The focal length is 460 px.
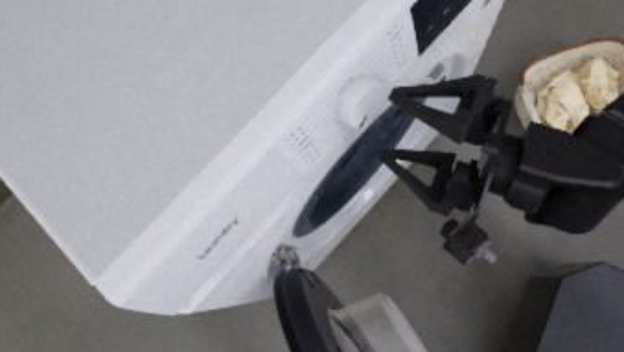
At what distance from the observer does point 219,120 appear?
17.34 inches

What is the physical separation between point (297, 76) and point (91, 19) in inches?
9.07

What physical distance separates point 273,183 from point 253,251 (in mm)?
122

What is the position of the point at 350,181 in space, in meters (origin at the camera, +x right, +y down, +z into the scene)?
(0.081, 0.009, 0.958)

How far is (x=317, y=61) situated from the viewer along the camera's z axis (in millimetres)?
439

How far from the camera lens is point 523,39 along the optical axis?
1.29 m

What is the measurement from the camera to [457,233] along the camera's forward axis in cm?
37.2

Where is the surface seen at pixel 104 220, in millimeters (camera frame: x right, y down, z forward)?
(-191, 39, 437)

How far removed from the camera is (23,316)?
134.1 cm

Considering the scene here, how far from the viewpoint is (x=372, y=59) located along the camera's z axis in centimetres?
46.2

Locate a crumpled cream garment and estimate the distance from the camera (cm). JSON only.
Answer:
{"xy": [599, 85], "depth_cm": 114.1}

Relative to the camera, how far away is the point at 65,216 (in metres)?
0.44

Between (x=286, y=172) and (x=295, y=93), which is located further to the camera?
(x=286, y=172)

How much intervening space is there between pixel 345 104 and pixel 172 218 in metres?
0.20

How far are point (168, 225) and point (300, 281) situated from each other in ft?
1.00

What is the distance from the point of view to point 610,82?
1.16m
